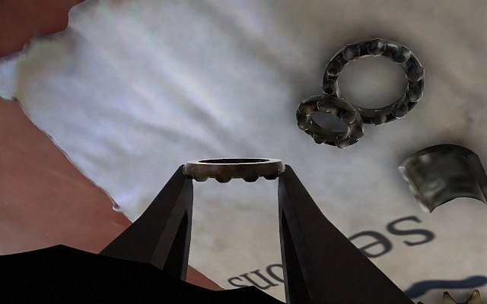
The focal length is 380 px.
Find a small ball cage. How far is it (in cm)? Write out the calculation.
Pixel: (327, 106)
Endpoints: (296, 114), (363, 128)
Apparent size = √((363 − 296)² + (128 − 114)²) = 68 px
Physical size ≈ 2.5 cm
Depth = focal length × physical size / apparent size = 380 × 2.5 / 68 = 14.0 cm
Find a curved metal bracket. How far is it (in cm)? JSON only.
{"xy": [430, 167], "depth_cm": 14.1}
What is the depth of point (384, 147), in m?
0.15
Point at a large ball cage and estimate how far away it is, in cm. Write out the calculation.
Pixel: (409, 64)
Endpoints: (339, 50), (413, 107)
Apparent size = √((413 − 339)² + (107 − 50)²) = 93 px
Physical size ≈ 3.2 cm
Depth = focal length × physical size / apparent size = 380 × 3.2 / 93 = 13.1 cm
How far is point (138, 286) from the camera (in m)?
0.02
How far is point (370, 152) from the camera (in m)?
0.15
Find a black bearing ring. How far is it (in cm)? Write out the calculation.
Pixel: (231, 169)
Endpoints: (182, 170), (284, 170)
Apparent size = 284 − 182 = 102 px
Physical size ≈ 3.1 cm
Depth = focal length × physical size / apparent size = 380 × 3.1 / 102 = 11.5 cm
